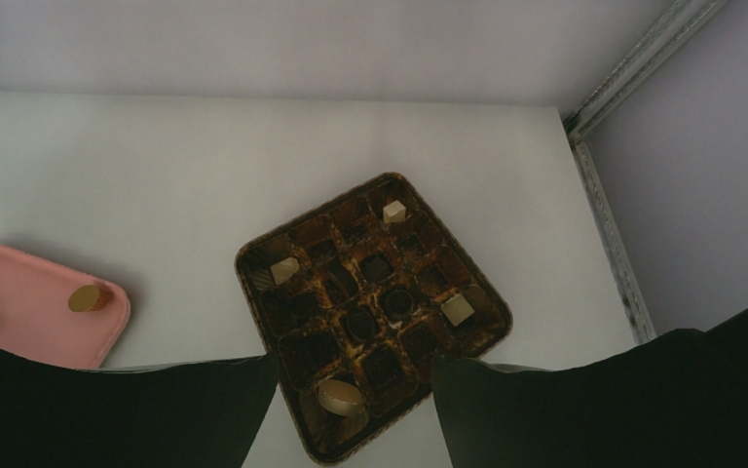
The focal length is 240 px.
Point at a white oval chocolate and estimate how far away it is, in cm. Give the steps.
Location: (334, 390)
Opposite edges: (318, 390), (362, 405)
Span in the image = √((362 − 318)² + (405 − 390)²) = 46 px
Actual span ≈ 3.9 cm
Depth = focal length × actual span / span in the image = 240 × 3.9 / 46 = 20.3 cm
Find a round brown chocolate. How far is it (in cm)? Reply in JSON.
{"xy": [94, 293], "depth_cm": 24.0}
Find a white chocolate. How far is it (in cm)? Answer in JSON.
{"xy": [459, 310], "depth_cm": 23.0}
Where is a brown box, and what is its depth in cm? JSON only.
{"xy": [243, 288], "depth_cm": 20.0}
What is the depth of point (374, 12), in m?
0.266
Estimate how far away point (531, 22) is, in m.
0.269
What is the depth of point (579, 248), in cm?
27.7
